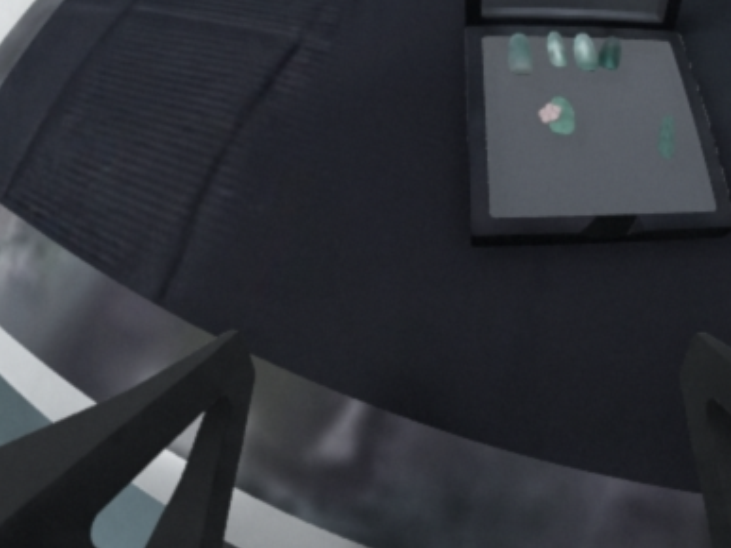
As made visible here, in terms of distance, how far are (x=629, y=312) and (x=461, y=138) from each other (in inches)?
3.32

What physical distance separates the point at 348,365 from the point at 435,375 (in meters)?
0.027

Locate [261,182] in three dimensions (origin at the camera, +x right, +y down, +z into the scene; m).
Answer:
(-0.039, -0.032, 0.187)

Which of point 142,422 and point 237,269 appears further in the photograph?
point 237,269

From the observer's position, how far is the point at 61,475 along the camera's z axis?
6.0 centimetres

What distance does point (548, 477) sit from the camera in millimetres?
138

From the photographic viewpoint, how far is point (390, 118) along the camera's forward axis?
0.187 metres

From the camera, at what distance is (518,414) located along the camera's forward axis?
0.479 ft

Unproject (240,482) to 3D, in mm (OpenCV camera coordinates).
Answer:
(-41, 66, 155)

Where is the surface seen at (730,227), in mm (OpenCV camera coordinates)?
(118, -12, 140)

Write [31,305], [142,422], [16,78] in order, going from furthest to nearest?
1. [16,78]
2. [31,305]
3. [142,422]

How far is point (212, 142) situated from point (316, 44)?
6.0cm

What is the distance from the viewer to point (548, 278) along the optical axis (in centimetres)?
15.7

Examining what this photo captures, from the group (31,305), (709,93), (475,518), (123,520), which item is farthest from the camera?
(123,520)

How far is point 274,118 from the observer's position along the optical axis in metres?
0.194

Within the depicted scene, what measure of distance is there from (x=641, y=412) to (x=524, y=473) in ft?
0.130

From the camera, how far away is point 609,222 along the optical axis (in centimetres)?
15.0

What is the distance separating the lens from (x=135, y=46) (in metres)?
0.222

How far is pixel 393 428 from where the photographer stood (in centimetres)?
15.2

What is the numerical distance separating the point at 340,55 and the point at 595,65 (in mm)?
103

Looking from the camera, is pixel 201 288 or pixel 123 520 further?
pixel 123 520

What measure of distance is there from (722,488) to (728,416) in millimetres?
16

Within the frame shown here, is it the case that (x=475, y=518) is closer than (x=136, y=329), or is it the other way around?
(x=475, y=518)
